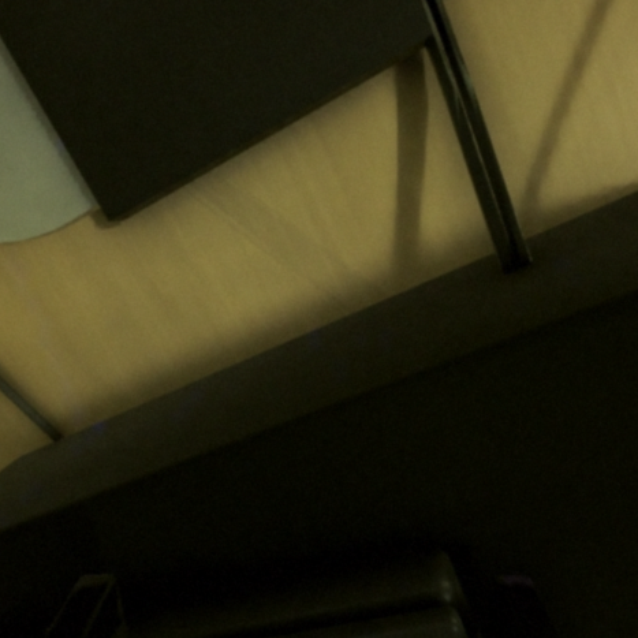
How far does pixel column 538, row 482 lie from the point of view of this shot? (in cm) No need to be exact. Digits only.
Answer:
10
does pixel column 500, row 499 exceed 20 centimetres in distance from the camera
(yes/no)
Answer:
no
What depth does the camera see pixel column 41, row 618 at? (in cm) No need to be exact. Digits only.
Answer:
13
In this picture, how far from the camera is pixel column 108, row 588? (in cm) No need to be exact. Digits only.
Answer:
9
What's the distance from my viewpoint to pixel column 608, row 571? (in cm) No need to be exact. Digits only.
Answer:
10
